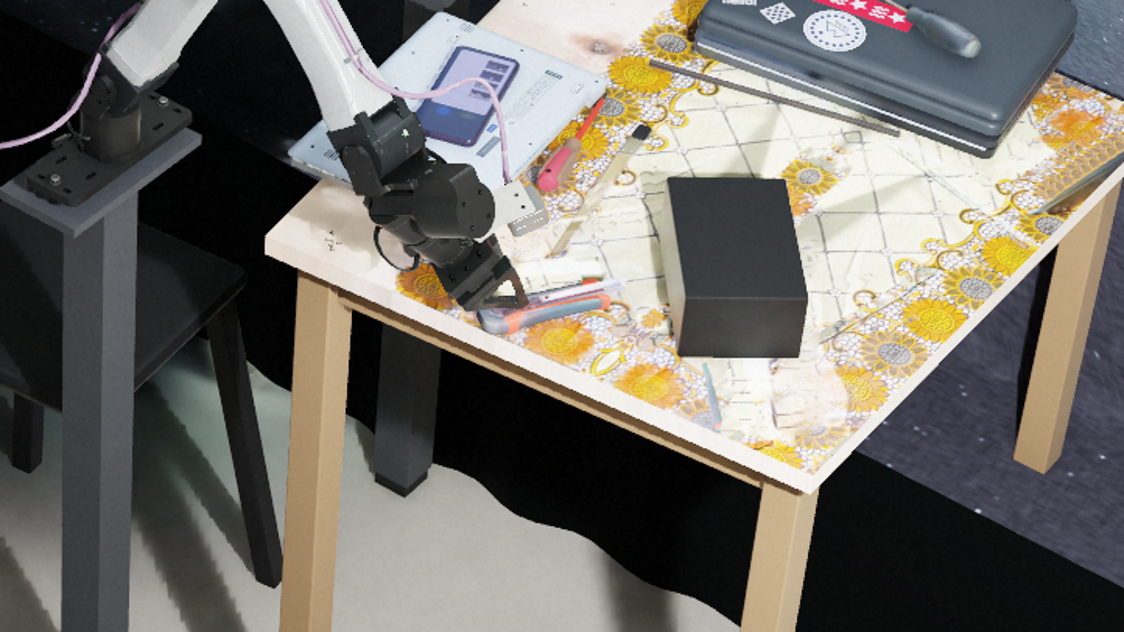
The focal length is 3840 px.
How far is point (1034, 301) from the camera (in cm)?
477.1
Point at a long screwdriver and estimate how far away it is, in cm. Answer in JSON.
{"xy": [947, 38], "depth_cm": 434.5}
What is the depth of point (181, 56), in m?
5.13
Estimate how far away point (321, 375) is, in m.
4.19
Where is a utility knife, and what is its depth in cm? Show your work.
Location: (593, 294)
Edge pixels: (481, 324), (625, 285)
Span in the image = sqrt((625 - 481)^2 + (324 - 285)^2) = 149 px
True span: about 16.5 cm
Depth = focal length * true span / span in the image = 3840 * 16.5 / 149 = 425.2 cm
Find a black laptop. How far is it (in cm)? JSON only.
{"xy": [732, 53], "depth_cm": 438.1}
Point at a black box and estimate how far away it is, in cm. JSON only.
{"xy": [740, 291], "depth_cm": 395.7}
